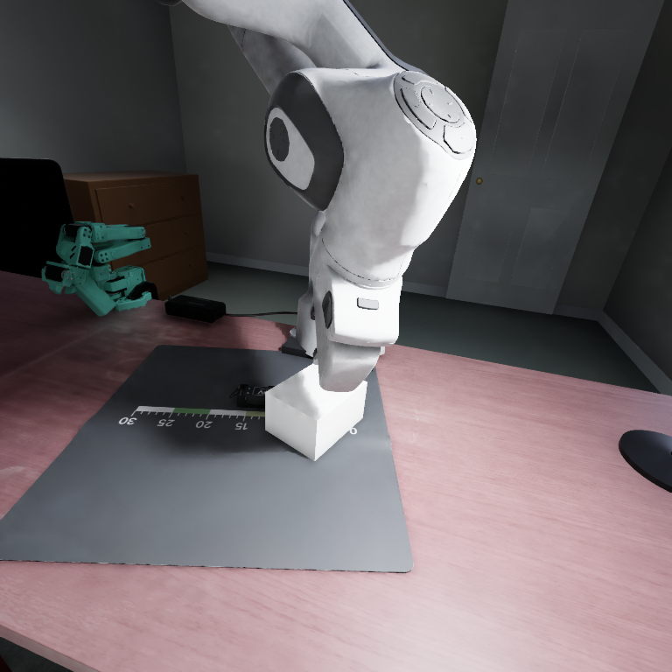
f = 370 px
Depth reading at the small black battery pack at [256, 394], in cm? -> 53
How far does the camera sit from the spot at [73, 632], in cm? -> 28
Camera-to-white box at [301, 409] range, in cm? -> 43
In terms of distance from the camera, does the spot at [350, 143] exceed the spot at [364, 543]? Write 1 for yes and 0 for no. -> 0
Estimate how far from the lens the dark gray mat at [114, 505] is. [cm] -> 38
